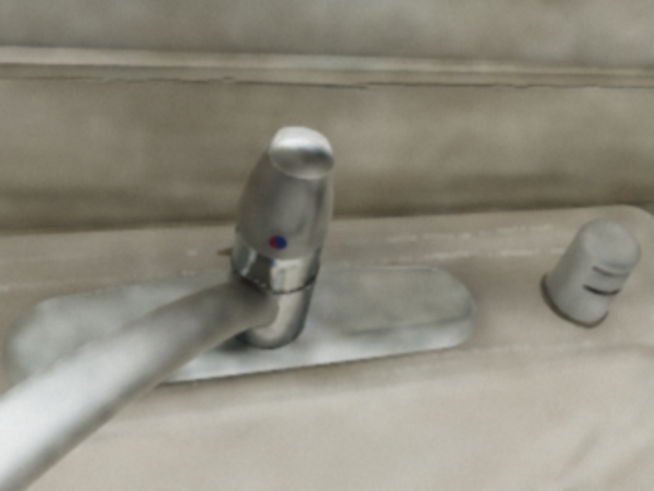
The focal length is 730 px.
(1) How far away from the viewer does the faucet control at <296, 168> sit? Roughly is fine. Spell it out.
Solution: twenty-three centimetres
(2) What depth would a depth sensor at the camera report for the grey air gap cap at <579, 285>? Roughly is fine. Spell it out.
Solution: forty-three centimetres
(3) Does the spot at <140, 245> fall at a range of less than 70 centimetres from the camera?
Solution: yes
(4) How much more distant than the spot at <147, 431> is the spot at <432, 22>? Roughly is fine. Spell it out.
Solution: seven centimetres
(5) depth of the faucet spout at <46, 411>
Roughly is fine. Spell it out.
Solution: twenty-one centimetres
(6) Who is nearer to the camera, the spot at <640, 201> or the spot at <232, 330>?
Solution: the spot at <232, 330>
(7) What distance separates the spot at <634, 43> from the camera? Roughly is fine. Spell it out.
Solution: forty-nine centimetres
